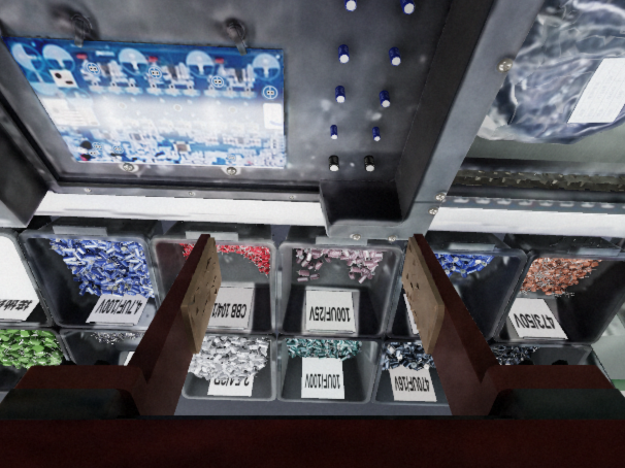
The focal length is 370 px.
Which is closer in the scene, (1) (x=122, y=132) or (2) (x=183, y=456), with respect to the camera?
(2) (x=183, y=456)

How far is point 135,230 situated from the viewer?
0.355 metres

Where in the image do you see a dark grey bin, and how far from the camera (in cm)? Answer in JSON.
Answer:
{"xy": [303, 385], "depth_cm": 48.4}

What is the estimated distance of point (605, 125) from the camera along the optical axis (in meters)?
0.348

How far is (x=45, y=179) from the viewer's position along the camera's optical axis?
29.5 cm

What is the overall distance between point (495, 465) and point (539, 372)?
1.12 inches

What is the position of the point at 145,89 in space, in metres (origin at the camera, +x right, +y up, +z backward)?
(-0.108, 0.094, -0.234)

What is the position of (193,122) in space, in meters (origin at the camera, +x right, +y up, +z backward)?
(-0.084, 0.078, -0.255)

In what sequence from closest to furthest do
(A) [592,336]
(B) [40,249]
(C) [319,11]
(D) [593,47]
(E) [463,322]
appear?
(E) [463,322] < (C) [319,11] < (D) [593,47] < (B) [40,249] < (A) [592,336]

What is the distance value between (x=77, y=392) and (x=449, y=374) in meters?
0.095

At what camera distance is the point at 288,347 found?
0.471 metres

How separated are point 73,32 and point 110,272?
0.275m

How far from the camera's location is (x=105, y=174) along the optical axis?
0.298 meters

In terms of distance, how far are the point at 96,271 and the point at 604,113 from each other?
537 millimetres

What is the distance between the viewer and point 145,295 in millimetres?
423

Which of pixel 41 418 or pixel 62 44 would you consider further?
pixel 62 44

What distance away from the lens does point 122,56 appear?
0.217 m

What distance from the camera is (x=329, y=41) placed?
21.2cm
